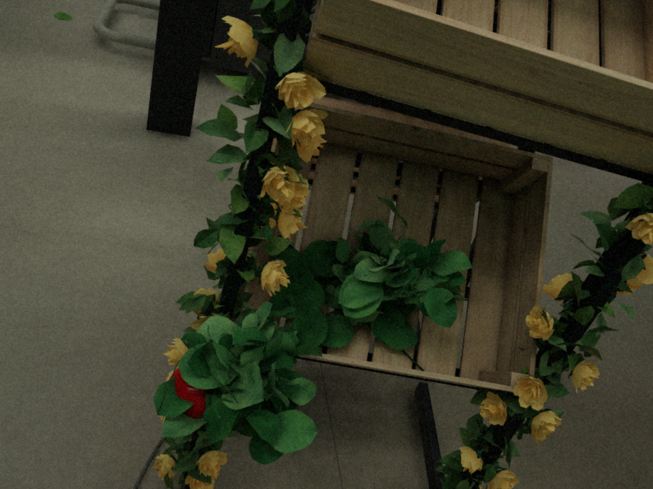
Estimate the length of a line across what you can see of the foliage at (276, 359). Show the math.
Real span ≈ 45.5 cm
Edges: (162, 433), (441, 253)
Apparent span = √((441 - 162)² + (433 - 253)²) = 332 px
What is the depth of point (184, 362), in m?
0.67
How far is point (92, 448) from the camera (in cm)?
103.5
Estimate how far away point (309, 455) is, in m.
1.15
